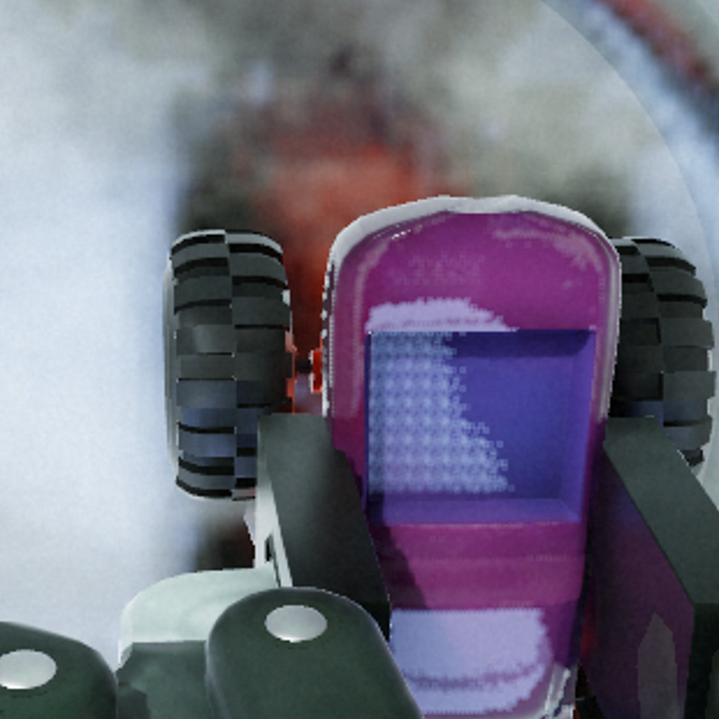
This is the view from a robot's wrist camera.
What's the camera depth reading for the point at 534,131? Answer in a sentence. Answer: By my estimate, the point at 534,131 is 19.6cm from the camera.
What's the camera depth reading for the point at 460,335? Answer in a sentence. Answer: By my estimate, the point at 460,335 is 15.8cm from the camera.
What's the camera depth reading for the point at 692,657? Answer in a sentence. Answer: By my estimate, the point at 692,657 is 13.7cm from the camera.
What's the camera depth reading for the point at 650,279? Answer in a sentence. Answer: By my estimate, the point at 650,279 is 18.2cm from the camera.
